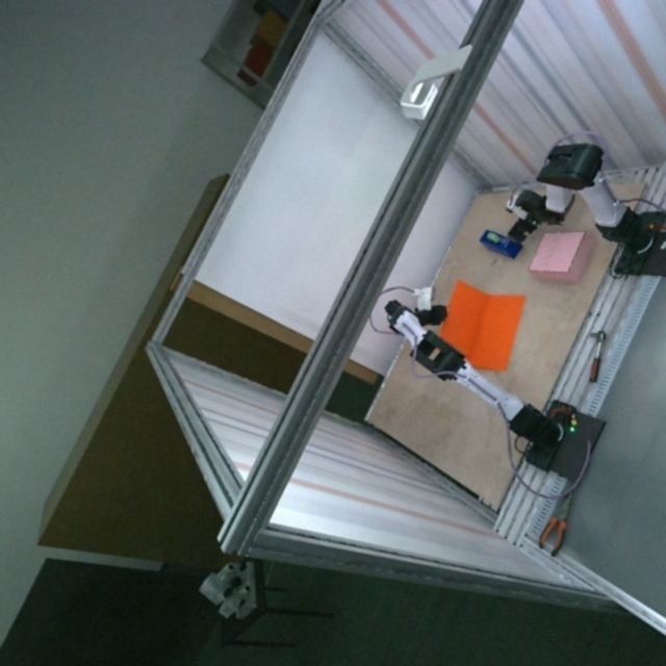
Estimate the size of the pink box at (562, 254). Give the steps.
Actual span ≈ 16.3 cm
Opposite edges: (551, 280), (572, 232)
Span in the image = √((572 - 551)² + (280 - 232)²) = 52 px
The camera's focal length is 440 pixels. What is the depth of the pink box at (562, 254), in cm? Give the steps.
Distance from the camera = focal length · actual span / span in the image = 440 · 16.3 / 52 = 137.9 cm
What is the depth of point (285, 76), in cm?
144.8
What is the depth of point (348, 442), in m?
1.510
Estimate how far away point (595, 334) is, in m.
1.253
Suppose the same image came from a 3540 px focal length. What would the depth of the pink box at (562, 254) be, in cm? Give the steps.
Distance from the camera = focal length · actual span / span in the image = 3540 · 16.3 / 52 = 1109.7 cm
